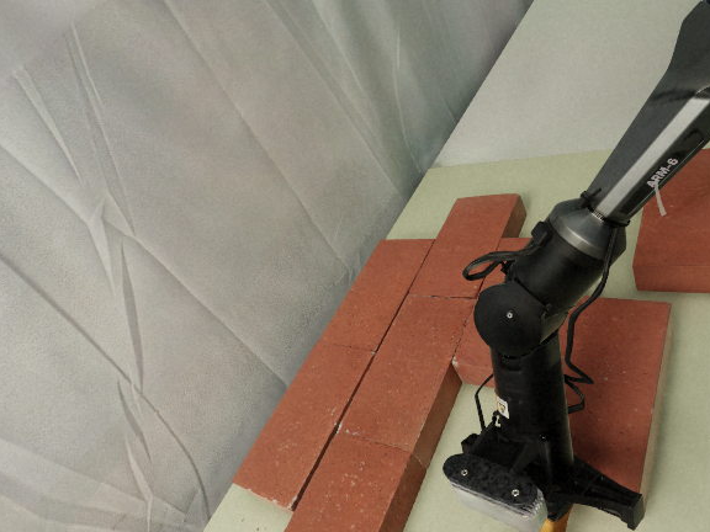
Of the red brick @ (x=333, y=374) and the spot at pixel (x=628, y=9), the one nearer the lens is the red brick @ (x=333, y=374).
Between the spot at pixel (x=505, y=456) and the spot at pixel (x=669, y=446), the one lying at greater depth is the spot at pixel (x=669, y=446).
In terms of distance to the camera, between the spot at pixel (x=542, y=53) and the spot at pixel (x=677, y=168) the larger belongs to the spot at pixel (x=542, y=53).
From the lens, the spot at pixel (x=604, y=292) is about 66.8 centimetres away.
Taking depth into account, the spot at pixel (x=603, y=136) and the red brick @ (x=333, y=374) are 66.7 centimetres apart.
